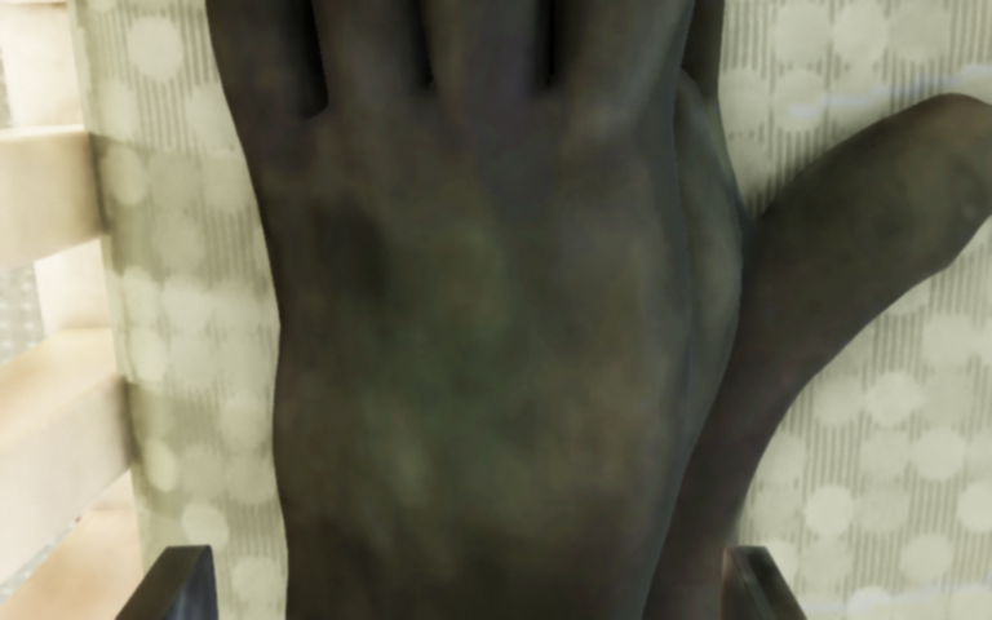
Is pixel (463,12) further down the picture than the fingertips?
Nope
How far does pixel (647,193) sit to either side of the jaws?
Right: 3.1 centimeters
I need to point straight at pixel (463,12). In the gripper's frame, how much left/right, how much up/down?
Left: 0.1 centimeters, up: 9.6 centimeters
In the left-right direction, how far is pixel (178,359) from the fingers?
Left: 7.6 centimeters
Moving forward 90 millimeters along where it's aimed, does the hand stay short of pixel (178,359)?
Nope
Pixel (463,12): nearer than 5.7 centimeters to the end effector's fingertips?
Nope
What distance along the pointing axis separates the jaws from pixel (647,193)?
0.6 centimeters
